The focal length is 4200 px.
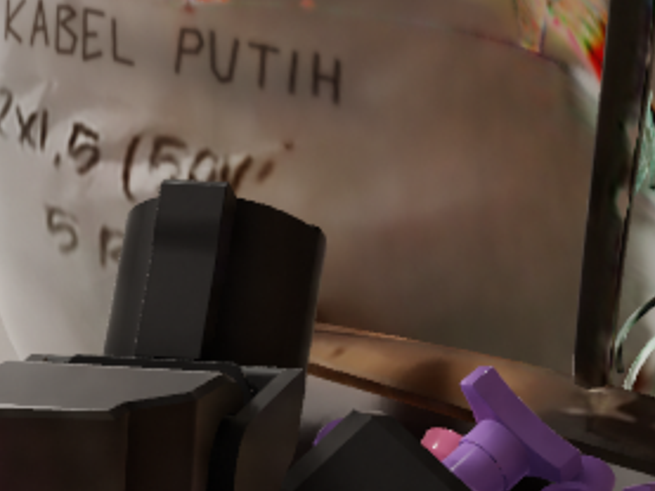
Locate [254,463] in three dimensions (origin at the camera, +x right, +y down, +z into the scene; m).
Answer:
(-0.019, 0.056, 1.073)

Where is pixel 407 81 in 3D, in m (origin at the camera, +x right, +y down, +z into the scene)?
(0.028, -0.057, 1.469)

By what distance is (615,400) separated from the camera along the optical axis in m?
1.460

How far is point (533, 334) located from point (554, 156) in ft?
0.242

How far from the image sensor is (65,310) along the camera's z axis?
1.584m

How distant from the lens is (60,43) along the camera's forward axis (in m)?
1.497

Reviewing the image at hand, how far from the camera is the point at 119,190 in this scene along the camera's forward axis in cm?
151.1

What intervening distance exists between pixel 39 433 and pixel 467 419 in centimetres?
52.7

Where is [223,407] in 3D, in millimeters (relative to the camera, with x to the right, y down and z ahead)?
(-26, 41, 1068)

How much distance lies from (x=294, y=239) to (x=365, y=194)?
332 millimetres

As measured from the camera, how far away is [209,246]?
1.138 m

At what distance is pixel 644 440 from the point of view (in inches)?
56.78

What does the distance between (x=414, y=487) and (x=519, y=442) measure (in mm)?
176

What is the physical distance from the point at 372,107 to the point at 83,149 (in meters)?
0.112

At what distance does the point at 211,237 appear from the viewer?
3.733 ft

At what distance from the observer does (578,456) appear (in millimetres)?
1402

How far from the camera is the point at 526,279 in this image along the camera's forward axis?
154.0cm
